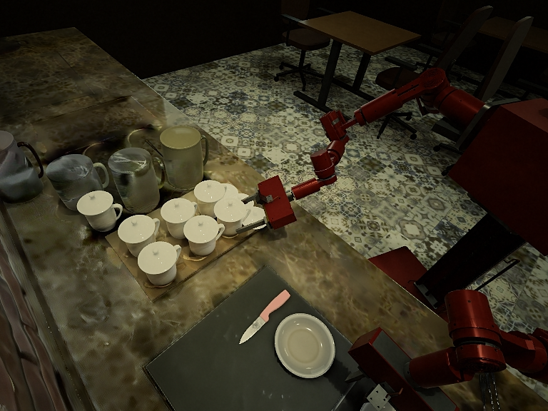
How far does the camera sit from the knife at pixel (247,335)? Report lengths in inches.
about 28.4 in
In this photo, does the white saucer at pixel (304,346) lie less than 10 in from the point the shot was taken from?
no
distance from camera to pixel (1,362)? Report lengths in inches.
about 15.2 in
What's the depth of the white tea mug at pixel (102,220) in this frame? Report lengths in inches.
about 32.5 in
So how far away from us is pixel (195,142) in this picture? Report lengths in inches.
about 36.8 in
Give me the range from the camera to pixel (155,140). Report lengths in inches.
about 47.4 in
